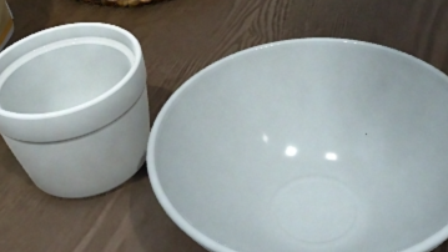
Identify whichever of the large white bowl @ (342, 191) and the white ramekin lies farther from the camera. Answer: the white ramekin
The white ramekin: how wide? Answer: ~0.077 meters
